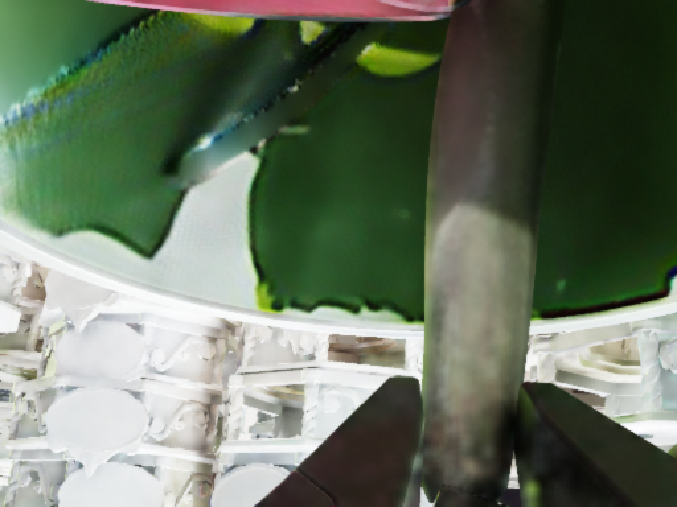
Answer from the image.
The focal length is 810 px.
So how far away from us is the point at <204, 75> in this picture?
0.205 m.
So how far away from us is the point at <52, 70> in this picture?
0.165 m.
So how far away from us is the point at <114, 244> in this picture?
0.187 m.
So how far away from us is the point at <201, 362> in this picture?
0.453 m.
